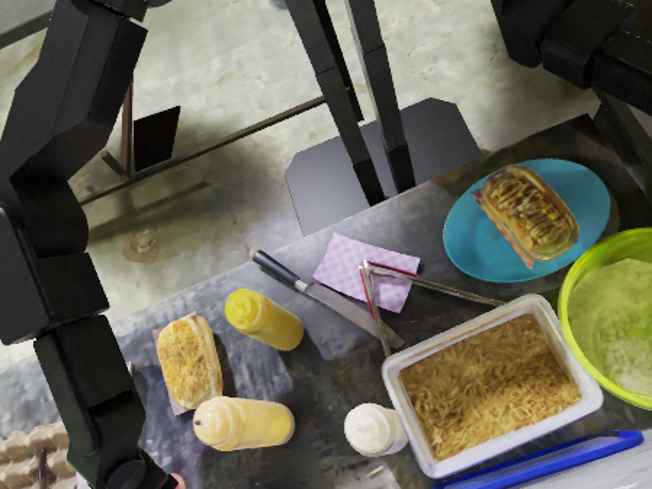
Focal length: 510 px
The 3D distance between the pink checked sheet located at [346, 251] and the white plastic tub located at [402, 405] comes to 29.7 cm.
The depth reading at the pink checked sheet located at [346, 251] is 92.5 cm.
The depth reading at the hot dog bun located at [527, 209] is 81.6 cm.
